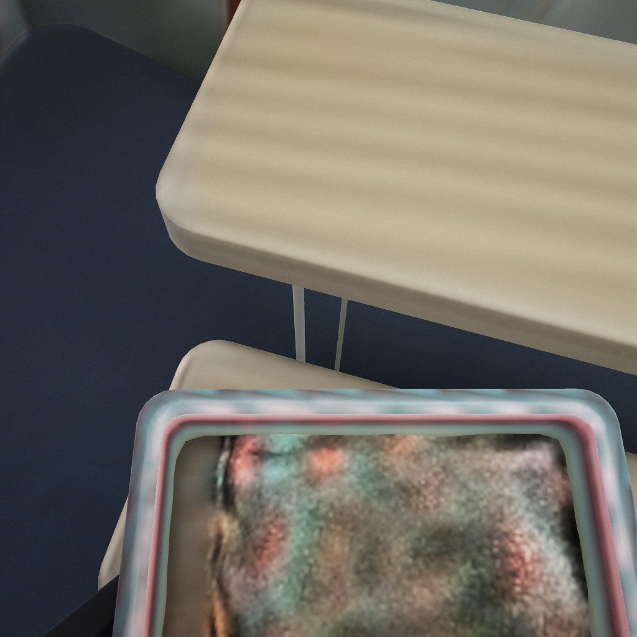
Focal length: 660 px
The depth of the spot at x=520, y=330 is 9 centimeters.
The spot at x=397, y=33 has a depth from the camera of 11 centimeters.
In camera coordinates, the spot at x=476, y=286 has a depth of 9 centimeters.
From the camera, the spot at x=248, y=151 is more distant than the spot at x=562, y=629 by 3 centimeters.
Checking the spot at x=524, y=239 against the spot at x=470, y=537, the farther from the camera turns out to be the spot at x=524, y=239.
